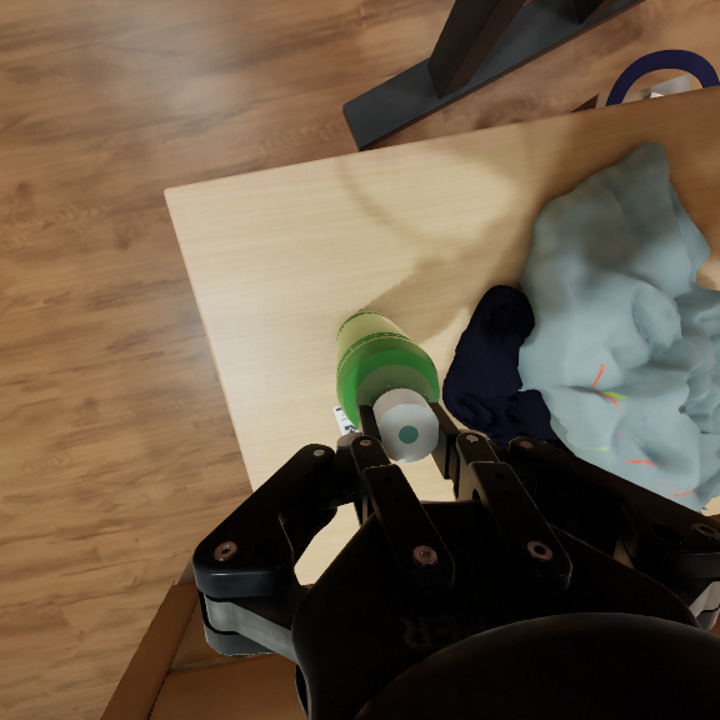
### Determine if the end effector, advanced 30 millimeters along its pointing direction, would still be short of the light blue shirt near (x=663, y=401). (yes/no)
Yes

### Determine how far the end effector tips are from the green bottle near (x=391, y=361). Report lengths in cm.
Around 3.2 centimeters

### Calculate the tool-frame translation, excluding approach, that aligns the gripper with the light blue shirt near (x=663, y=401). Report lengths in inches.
Right by 8.8 inches and down by 0.8 inches

